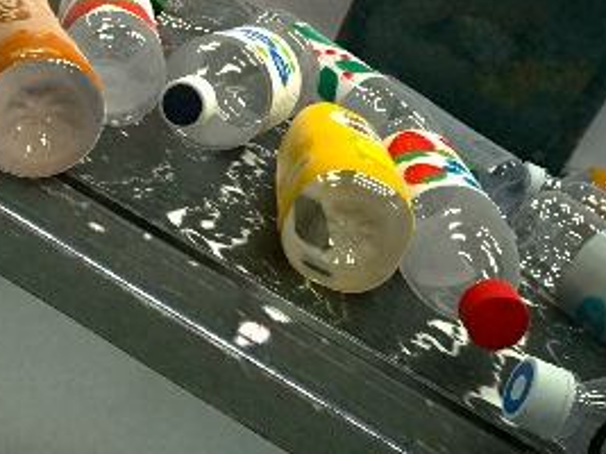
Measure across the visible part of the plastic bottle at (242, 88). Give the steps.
True size ≈ 6.9 cm
Edge pixels: (229, 30), (254, 136)
Size in pixels = √((254 - 229)² + (136 - 30)²) = 109 px
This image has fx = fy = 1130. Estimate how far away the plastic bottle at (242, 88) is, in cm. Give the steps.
Distance = focal length · true size / size in pixels = 1130 · 6.9 / 109 = 71.5 cm
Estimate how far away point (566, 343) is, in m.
0.68
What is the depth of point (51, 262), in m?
0.48
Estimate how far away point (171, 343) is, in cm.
46.3
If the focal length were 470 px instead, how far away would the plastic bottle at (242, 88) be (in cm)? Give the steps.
Distance = focal length · true size / size in pixels = 470 · 6.9 / 109 = 29.8 cm
